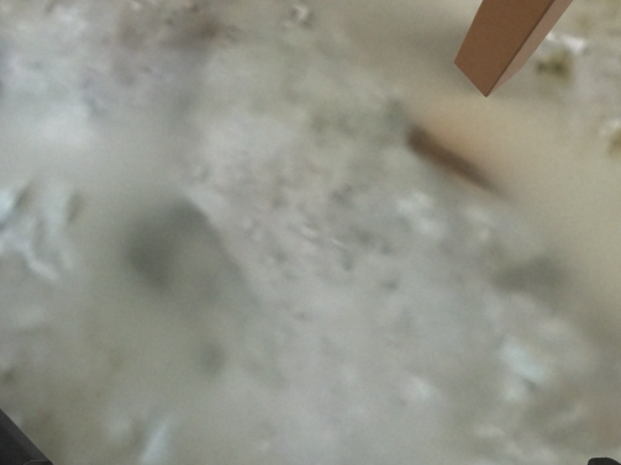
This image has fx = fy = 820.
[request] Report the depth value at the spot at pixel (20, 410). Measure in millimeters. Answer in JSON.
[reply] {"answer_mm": 768}
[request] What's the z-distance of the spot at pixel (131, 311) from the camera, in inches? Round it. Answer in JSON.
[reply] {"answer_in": 31}
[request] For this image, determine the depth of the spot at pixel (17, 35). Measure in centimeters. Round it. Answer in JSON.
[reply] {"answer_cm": 82}
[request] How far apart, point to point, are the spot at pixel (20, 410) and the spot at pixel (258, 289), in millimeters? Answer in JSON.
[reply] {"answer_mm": 247}
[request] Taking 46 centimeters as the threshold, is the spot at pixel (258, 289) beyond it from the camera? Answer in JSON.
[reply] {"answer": true}
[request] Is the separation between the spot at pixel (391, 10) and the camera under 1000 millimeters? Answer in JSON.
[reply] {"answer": true}
